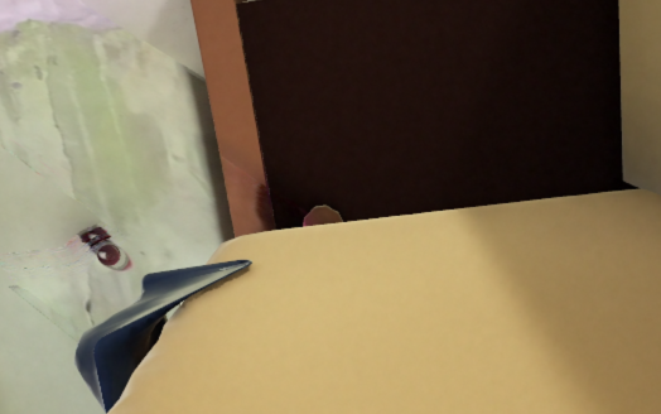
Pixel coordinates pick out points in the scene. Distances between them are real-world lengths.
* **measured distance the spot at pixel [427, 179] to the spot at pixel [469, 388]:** 44.0 cm
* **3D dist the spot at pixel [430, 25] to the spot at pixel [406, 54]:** 4.1 cm
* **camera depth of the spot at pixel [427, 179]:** 68.8 cm
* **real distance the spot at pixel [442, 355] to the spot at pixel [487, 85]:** 43.7 cm
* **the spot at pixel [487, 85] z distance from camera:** 65.8 cm
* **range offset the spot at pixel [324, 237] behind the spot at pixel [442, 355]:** 25.2 cm
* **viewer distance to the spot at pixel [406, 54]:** 65.7 cm
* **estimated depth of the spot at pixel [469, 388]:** 26.8 cm
